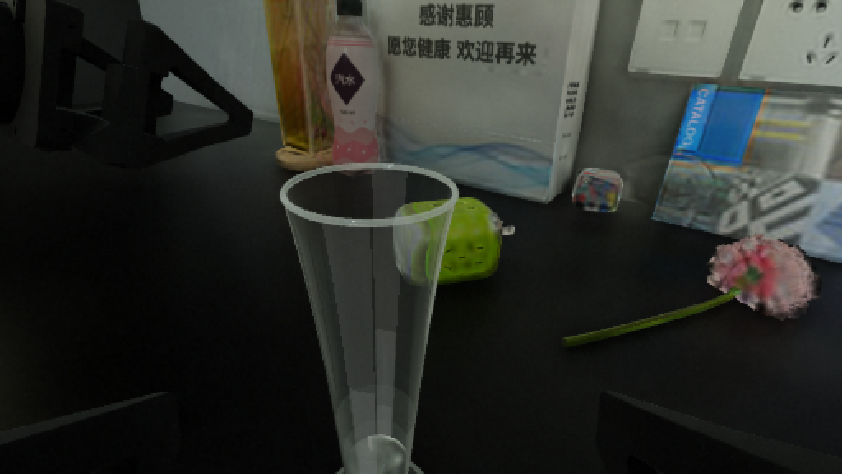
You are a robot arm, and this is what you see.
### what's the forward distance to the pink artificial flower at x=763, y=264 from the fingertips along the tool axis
0.208 m forward.

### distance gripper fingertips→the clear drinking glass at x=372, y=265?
Something like 0.036 m.

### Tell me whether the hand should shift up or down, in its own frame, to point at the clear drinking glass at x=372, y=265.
Go up.

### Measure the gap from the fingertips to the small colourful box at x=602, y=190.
Distance is 0.434 m.

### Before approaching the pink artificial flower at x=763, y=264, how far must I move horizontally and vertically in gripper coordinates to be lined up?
It's 0.256 m right and 0.020 m down.

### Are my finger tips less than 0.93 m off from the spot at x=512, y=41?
yep

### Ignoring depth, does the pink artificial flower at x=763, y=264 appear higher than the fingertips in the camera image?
Yep.

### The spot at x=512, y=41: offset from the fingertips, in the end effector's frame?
It's 0.103 m right, 0.170 m up and 0.386 m forward in the gripper's frame.

